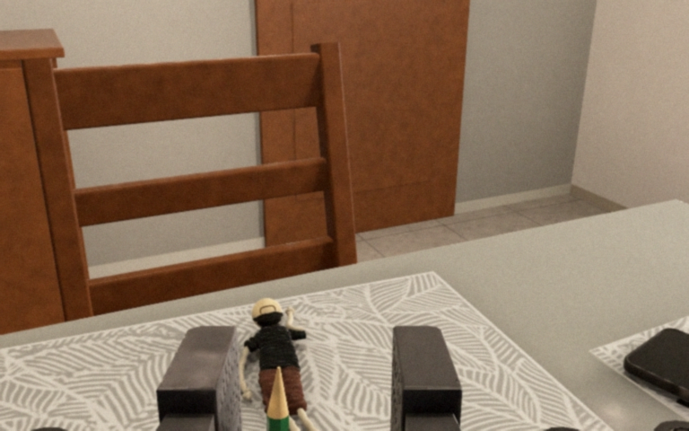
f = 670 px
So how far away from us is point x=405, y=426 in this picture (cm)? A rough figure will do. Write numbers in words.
nine centimetres

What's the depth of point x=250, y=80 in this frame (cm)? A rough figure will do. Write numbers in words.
eighty-five centimetres

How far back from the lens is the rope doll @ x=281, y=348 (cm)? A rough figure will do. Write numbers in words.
forty-nine centimetres

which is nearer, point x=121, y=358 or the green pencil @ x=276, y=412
the green pencil @ x=276, y=412

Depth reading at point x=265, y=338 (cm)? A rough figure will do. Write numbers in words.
fifty centimetres

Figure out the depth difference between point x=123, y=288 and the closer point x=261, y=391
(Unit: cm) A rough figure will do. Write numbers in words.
thirty-six centimetres

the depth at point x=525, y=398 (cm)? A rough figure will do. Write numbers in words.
forty-seven centimetres

